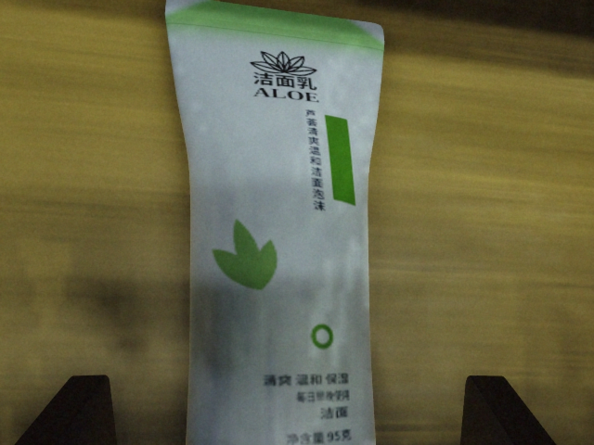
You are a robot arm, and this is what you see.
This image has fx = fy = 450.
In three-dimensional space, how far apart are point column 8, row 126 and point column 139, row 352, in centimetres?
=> 7.3 cm.
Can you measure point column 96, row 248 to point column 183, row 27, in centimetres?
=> 6.6 cm.
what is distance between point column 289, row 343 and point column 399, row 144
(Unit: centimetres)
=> 8.3 cm.
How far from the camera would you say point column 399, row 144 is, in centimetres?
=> 14.3 cm.
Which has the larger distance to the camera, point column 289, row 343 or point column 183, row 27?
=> Point column 183, row 27.
